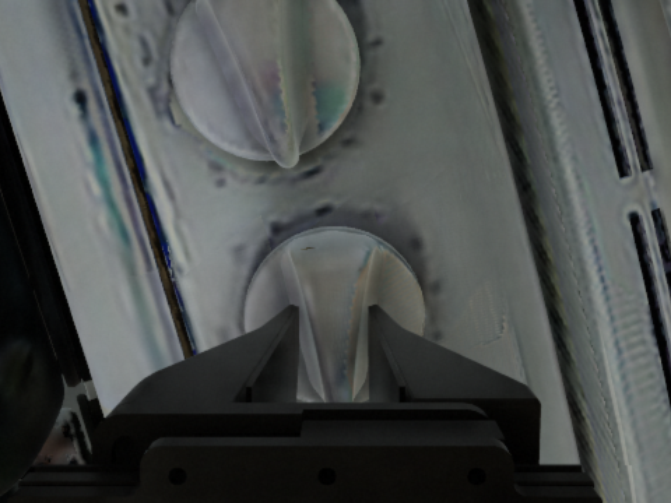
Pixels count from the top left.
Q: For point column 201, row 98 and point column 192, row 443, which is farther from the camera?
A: point column 201, row 98
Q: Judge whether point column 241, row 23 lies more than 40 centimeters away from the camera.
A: no
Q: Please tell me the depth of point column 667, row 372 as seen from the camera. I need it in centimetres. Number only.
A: 23.8
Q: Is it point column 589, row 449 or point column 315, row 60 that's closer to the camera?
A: point column 315, row 60
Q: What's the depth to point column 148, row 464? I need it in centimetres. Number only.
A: 9.9
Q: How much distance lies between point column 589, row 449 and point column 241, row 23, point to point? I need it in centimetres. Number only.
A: 17.7
